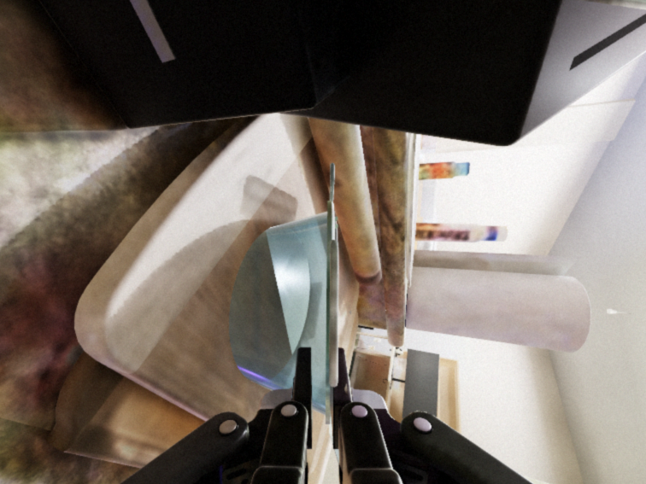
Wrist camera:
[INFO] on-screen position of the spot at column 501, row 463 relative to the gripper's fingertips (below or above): below
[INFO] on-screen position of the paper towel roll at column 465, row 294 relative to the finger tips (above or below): above
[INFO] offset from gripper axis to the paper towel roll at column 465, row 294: 270 millimetres right, then 84 millimetres down
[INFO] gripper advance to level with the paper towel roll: 340 millimetres
